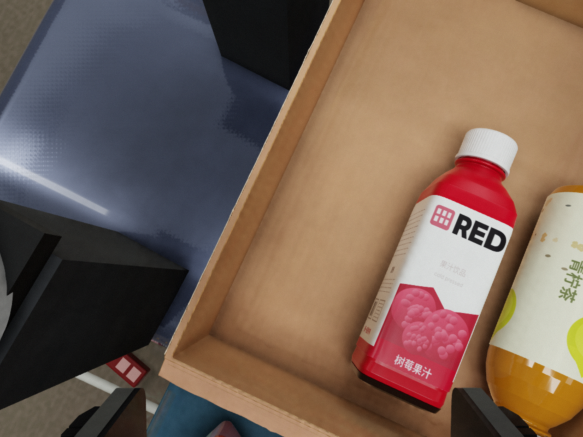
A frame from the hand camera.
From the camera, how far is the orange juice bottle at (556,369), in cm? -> About 29.4 cm from the camera.
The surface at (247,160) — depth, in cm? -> Somewhere near 84.7 cm.
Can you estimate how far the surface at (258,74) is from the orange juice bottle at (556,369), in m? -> About 0.705 m.
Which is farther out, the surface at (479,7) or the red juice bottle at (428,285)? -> The surface at (479,7) is further away.
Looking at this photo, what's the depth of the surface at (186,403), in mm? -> About 363 mm from the camera.
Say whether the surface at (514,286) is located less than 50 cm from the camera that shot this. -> Yes
